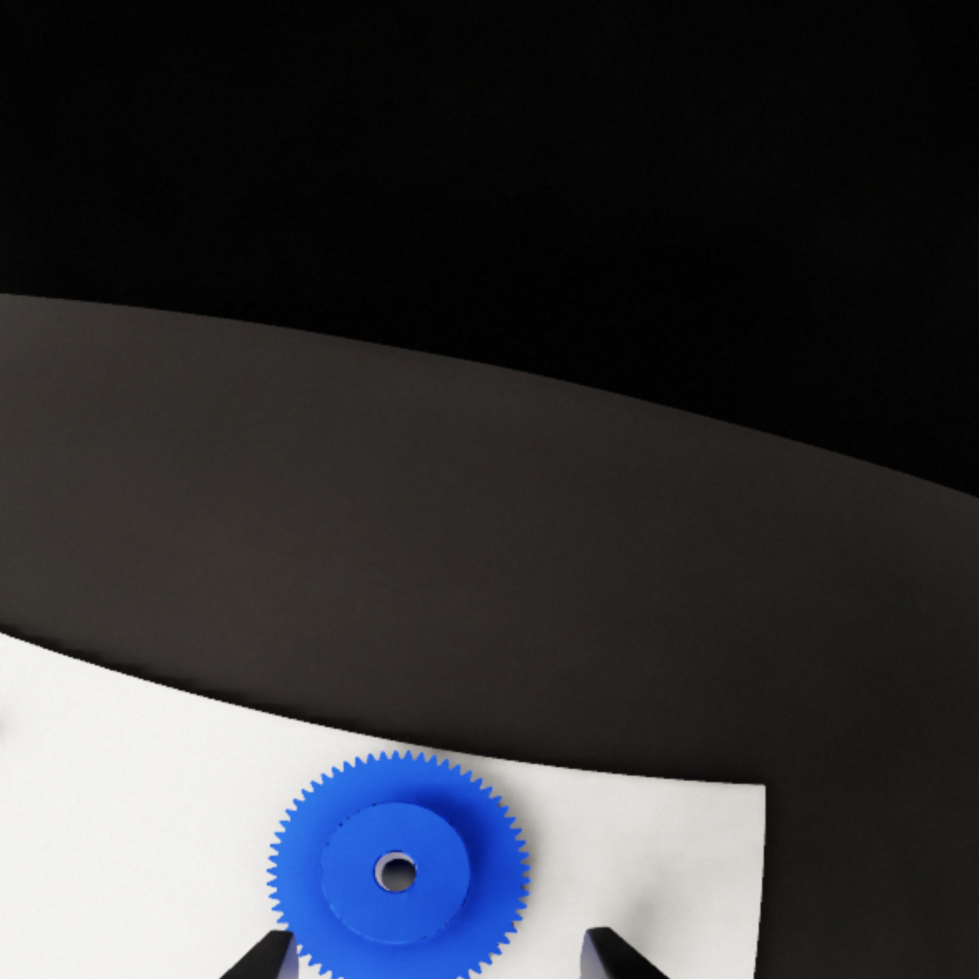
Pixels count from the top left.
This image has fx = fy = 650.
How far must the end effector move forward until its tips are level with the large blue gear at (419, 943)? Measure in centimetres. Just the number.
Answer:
2.8
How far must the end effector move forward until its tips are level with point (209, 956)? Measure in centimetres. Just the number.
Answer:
3.0
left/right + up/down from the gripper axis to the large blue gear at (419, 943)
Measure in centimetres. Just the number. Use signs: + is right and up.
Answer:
(-0.4, -2.5)
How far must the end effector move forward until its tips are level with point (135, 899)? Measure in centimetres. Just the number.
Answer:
3.8
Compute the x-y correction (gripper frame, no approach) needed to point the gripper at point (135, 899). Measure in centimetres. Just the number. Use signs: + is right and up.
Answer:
(-7.8, -2.8)
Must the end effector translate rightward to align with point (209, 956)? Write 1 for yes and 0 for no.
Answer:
0
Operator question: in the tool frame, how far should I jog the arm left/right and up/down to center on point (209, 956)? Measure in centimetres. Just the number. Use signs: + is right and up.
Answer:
(-5.7, -3.7)
